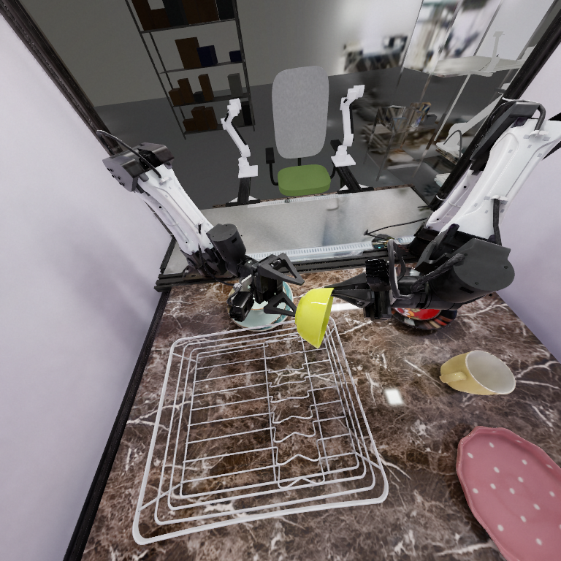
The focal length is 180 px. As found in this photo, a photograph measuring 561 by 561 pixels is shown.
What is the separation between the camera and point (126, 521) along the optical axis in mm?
350

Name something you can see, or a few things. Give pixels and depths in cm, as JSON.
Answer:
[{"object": "white wire dish rack", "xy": [313, 508], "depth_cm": 26.7}, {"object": "lime green container", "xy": [319, 310], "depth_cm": 27.9}, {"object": "black rimmed plate", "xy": [437, 323], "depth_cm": 49.5}, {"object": "yellow mug", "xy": [476, 367], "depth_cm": 41.3}]

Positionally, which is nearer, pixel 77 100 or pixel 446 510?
pixel 446 510

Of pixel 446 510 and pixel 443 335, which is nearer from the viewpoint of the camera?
pixel 446 510

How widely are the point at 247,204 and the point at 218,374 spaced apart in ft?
2.671

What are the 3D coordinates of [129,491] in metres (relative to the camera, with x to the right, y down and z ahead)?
(-0.322, 0.449, 0.373)

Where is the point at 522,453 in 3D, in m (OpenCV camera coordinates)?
(0.487, 0.349, 0.352)

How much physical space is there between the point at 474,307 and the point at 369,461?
1.798 ft

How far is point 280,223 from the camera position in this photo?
834 mm

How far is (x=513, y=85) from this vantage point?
1.636 feet

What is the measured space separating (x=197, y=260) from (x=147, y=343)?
34.1 cm

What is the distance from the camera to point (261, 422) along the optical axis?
42.1 centimetres

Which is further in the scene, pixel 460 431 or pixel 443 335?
pixel 443 335

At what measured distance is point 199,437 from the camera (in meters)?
0.414

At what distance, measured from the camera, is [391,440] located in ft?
1.262

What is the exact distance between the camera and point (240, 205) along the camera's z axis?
95.0cm

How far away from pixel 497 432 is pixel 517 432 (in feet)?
0.210

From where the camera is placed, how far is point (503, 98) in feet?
1.691
